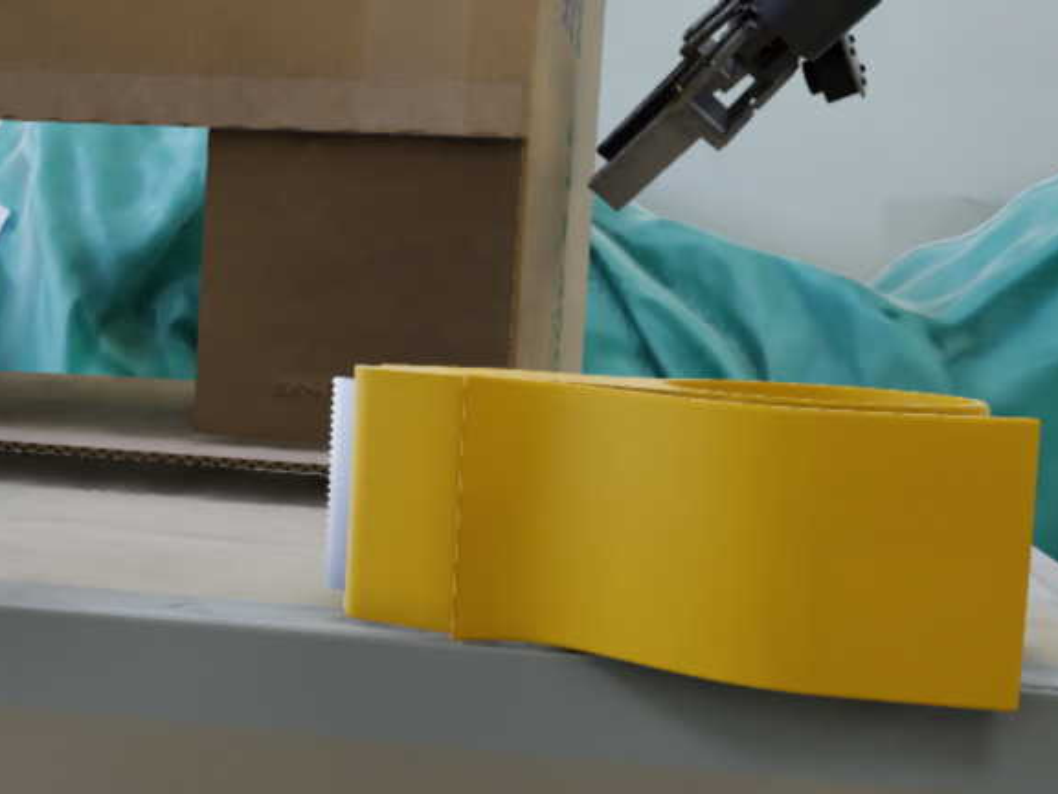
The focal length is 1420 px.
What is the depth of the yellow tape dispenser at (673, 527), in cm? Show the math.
Real size: about 15.5 cm
Endpoints: (328, 498), (1030, 557)
Size in the image = sqrt((1030 - 328)^2 + (557 - 498)^2) = 704 px
Depth = focal length * real size / size in the image = 1420 * 15.5 / 704 = 31.3 cm
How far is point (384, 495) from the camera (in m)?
0.32
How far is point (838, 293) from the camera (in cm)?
117.1
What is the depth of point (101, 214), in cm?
109.7
